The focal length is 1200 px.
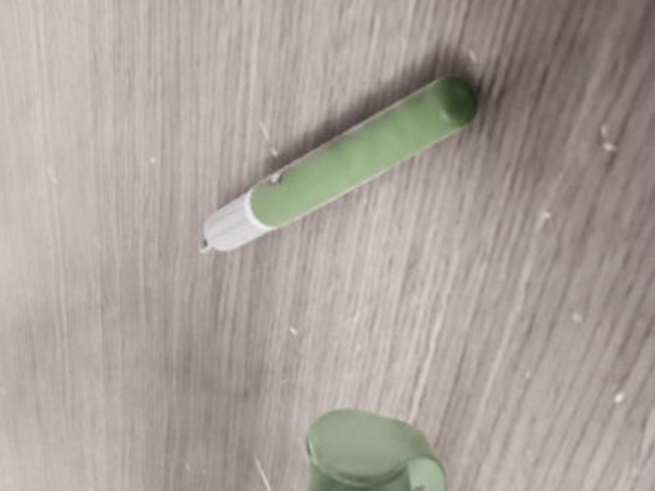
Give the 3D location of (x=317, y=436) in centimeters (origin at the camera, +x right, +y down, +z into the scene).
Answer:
(-0.1, 2.2, 14.2)

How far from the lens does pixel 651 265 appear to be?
0.202 meters

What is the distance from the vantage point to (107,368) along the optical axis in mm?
446

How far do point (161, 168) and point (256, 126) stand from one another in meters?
0.058

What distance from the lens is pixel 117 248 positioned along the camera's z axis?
386mm

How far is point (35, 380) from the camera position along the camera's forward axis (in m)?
0.525

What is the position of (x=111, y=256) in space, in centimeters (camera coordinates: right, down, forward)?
(-6.9, 0.3, 39.3)

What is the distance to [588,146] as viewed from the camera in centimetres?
20.1

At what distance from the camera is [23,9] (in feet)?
1.174

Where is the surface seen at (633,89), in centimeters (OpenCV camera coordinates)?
(4.9, -2.5, 18.7)

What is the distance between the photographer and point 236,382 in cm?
36.2

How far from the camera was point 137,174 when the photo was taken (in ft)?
1.144

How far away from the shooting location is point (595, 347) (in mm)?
224
